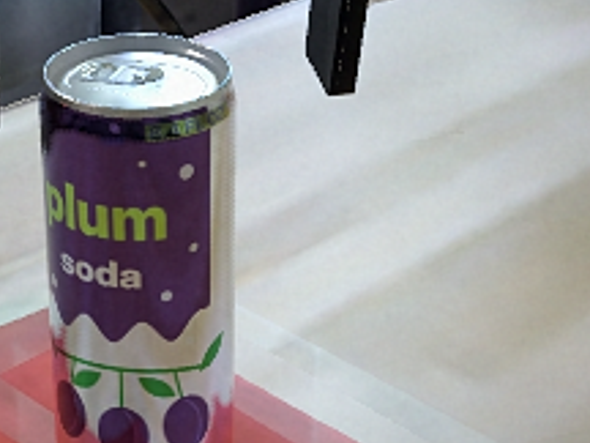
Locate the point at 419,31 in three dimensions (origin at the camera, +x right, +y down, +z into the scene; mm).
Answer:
(63, -97, 820)

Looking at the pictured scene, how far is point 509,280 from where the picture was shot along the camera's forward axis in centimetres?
60.5

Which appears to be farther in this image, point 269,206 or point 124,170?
point 269,206

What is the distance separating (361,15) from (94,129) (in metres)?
0.07

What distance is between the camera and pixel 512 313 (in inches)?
23.01

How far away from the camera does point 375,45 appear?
0.80 meters

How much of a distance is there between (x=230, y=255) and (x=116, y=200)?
0.144 ft

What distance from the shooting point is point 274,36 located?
2.657ft

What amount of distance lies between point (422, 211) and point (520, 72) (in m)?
0.15

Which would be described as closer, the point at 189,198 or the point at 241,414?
the point at 189,198

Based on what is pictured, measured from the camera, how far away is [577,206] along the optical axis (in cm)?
65.8

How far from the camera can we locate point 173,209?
416 millimetres

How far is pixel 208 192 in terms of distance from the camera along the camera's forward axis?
0.42 metres

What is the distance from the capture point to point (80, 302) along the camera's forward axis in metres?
0.43

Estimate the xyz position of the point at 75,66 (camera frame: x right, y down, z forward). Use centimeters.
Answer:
(-6.0, -4.2, 43.3)

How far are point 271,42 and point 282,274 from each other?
22.8cm

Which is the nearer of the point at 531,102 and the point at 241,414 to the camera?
the point at 241,414
